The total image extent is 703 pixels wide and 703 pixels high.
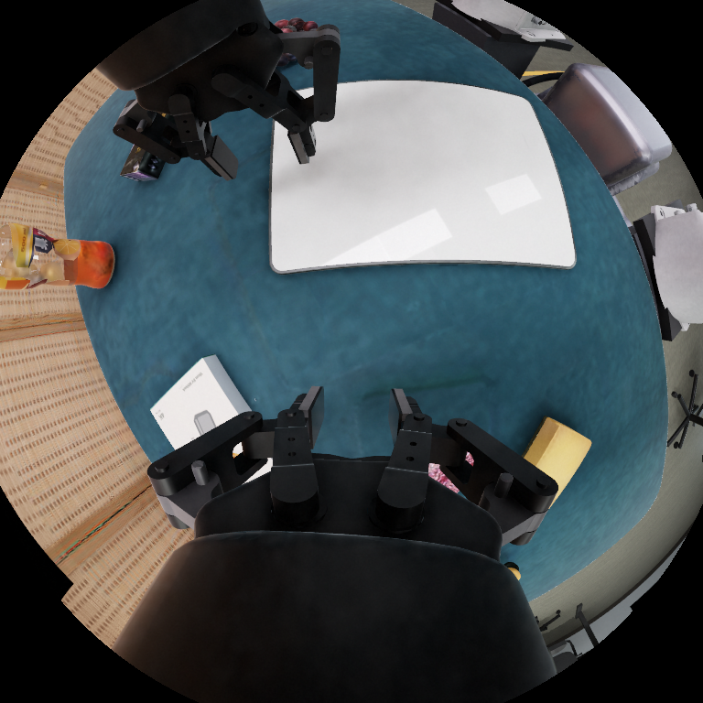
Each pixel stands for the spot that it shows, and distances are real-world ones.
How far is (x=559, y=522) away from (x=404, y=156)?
483 millimetres

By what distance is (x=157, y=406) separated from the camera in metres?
0.231

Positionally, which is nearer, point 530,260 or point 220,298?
point 530,260

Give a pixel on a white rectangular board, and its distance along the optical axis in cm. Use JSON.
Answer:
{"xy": [470, 173], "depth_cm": 18.7}

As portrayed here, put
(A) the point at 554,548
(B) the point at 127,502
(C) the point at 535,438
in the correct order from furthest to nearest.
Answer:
(B) the point at 127,502 → (A) the point at 554,548 → (C) the point at 535,438

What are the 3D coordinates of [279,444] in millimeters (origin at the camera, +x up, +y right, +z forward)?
(-30, -24, 81)

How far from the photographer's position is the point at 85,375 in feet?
1.413

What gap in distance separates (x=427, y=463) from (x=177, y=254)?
0.297 meters

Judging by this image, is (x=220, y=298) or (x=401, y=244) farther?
(x=220, y=298)

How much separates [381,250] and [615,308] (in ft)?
0.917

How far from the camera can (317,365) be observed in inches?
9.06

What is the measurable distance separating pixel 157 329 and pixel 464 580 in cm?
32.6

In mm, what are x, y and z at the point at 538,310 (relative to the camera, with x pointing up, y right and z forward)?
(38, 176, 203)

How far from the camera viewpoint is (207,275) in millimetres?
229

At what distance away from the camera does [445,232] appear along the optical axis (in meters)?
0.199

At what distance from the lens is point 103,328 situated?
0.254 m

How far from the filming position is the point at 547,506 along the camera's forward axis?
0.055 meters

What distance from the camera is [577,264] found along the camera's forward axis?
0.627ft

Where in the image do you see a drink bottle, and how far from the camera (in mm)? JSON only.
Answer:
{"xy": [72, 257], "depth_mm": 168}
